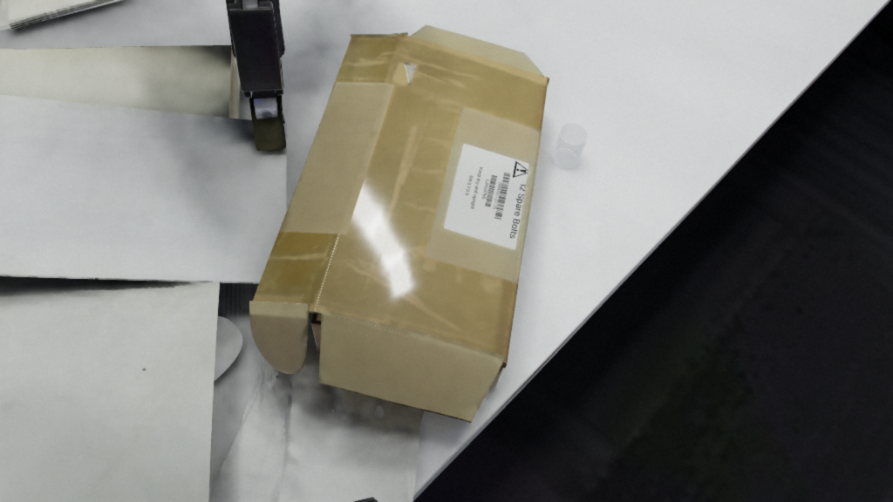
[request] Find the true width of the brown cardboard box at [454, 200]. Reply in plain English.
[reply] About 15.7 cm, judging by the image.
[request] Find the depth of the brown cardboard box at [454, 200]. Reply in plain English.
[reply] The camera is 48.5 cm from the brown cardboard box at [454, 200].
